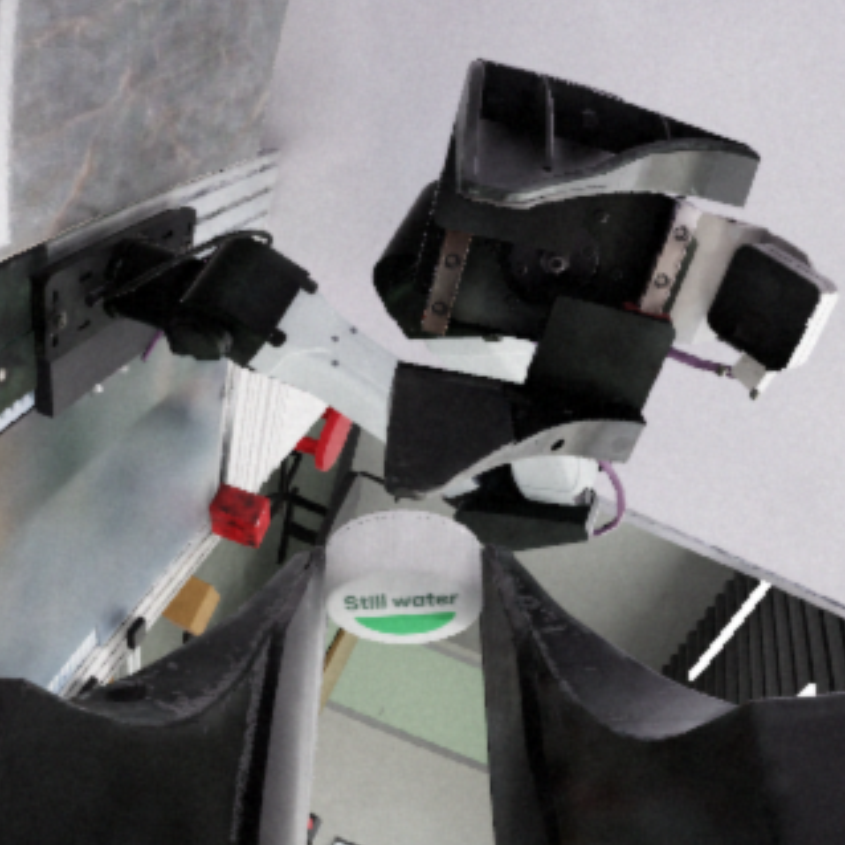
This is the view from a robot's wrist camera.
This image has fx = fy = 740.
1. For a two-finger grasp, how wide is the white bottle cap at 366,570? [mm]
Something like 29 millimetres.
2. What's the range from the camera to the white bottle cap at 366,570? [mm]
The depth is 133 millimetres.
